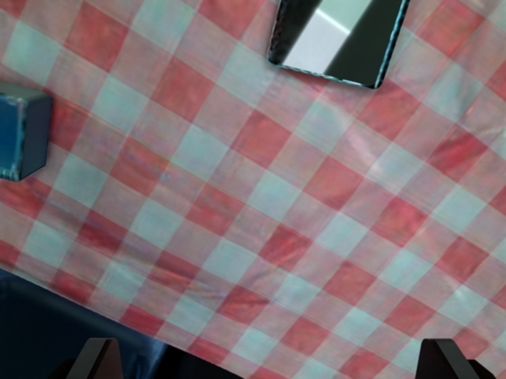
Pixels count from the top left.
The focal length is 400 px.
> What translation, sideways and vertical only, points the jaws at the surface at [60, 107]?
left 5.2 inches and up 1.8 inches
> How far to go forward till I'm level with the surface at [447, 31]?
~6.8 inches
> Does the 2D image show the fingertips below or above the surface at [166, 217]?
below
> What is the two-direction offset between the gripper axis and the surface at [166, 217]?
left 2.7 inches and down 1.3 inches
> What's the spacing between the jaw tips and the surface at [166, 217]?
~7.4 inches
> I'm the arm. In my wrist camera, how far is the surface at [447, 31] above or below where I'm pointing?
up 3.7 inches
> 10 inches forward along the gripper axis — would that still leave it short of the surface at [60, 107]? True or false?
false
